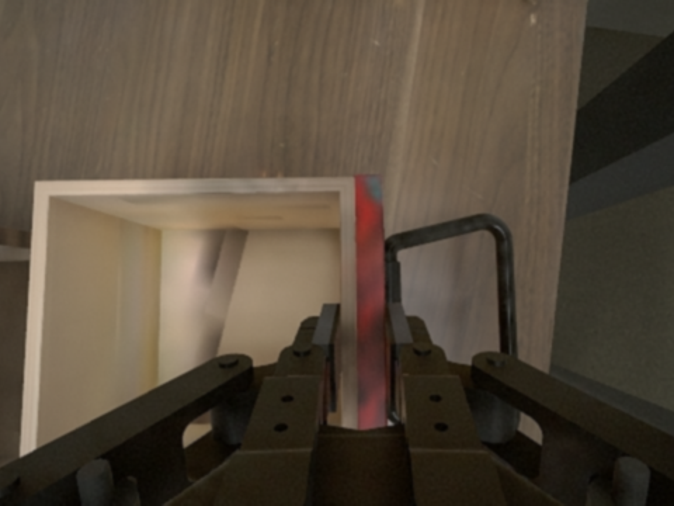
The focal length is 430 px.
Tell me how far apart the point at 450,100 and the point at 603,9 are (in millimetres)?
1155

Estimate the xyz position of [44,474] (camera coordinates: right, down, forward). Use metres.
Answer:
(-0.049, 0.037, 0.075)

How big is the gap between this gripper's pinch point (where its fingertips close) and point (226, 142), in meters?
0.185

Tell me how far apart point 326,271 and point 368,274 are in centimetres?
8.7

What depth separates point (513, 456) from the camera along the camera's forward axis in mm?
101

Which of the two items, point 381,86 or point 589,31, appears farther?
point 589,31

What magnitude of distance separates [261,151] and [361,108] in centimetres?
7.1

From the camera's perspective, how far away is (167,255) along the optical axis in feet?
0.772

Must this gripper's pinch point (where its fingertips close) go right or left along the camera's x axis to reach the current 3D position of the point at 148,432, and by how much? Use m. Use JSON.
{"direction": "left", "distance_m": 0.046}

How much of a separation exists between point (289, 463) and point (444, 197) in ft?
0.764

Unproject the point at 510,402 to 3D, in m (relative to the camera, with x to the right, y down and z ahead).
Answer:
(0.040, 0.034, 0.095)

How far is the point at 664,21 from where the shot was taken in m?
1.088

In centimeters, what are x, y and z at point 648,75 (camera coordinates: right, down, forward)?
(42.9, -24.5, 56.7)

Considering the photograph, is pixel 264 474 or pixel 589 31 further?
pixel 589 31

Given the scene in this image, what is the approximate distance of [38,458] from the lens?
0.079 m

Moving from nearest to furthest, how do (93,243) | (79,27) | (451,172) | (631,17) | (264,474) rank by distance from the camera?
(264,474)
(93,243)
(451,172)
(79,27)
(631,17)

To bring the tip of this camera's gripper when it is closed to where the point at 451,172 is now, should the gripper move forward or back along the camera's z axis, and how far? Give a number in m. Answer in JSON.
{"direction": "forward", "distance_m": 0.121}

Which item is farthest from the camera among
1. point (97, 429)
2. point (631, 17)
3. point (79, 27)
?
point (631, 17)

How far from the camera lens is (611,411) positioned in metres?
0.084

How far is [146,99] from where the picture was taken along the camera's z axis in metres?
0.290

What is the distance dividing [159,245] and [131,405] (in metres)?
0.152

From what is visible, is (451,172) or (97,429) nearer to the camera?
(97,429)

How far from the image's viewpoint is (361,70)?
0.930ft

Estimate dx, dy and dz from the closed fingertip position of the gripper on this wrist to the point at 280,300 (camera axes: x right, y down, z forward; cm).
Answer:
(-3.9, -0.5, 7.7)

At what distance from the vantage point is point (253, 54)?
28.9 cm

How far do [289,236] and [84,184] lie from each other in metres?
0.102

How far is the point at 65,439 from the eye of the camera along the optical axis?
3.30 inches
